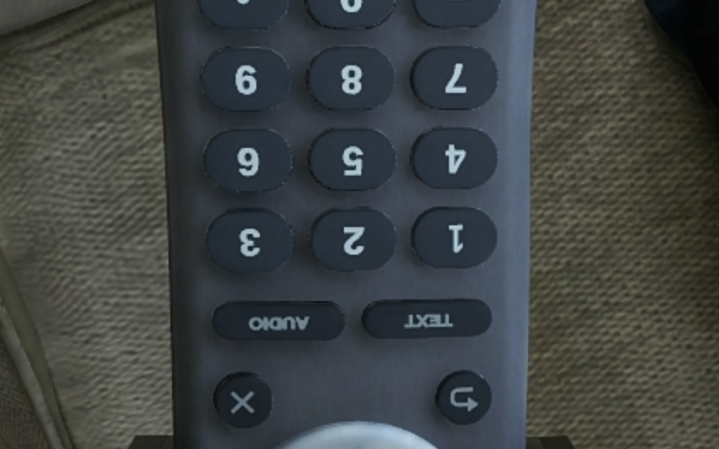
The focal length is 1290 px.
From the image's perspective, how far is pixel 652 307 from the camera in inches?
17.43

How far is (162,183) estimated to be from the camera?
43.8 cm

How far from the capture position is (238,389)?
0.16 meters

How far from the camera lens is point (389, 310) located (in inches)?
6.40

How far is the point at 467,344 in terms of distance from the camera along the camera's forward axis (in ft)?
0.54

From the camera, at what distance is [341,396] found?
16.5 centimetres

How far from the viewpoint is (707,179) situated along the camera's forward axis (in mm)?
443

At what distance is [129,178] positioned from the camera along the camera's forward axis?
43.7cm

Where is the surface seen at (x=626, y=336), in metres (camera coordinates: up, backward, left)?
(-0.039, -0.445, -0.092)

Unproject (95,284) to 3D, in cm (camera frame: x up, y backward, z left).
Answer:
(-2.1, -44.0, 9.1)

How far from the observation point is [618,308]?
44.6 centimetres

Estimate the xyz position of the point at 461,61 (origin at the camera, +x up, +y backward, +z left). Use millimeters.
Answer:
(20, -161, -13)
